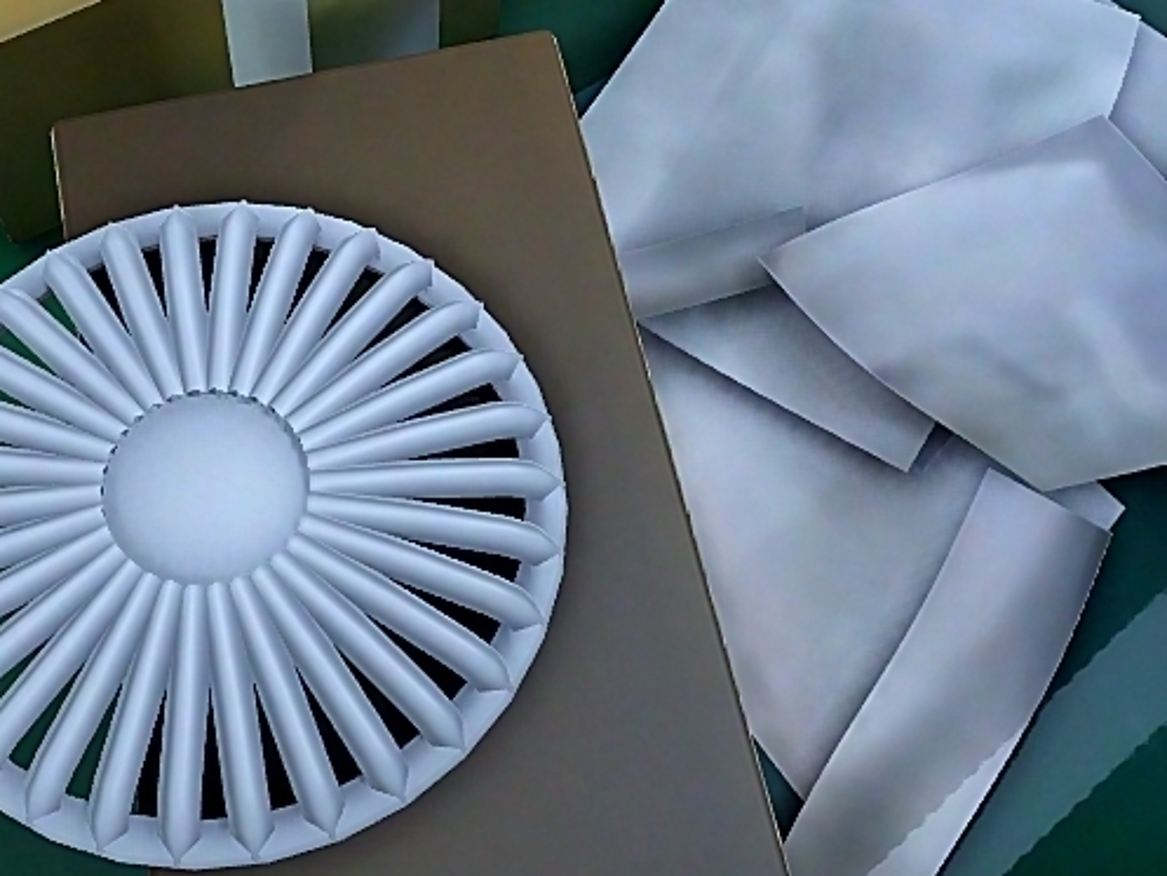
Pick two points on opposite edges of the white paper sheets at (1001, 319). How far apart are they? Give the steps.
Real size ≈ 9.7 cm
Opposite edges: (945, 178), (1068, 485)
Size in pixels = √((1068 − 945)² + (485 − 178)²) = 331 px
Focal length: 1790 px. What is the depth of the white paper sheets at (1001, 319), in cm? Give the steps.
Depth = focal length × real size / size in pixels = 1790 × 9.7 / 331 = 52.5 cm
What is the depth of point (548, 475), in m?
0.295
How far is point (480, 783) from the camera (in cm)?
28.2
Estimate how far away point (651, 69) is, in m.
0.566
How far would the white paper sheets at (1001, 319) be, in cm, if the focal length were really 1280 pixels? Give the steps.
Depth = focal length × real size / size in pixels = 1280 × 9.7 / 331 = 37.5 cm
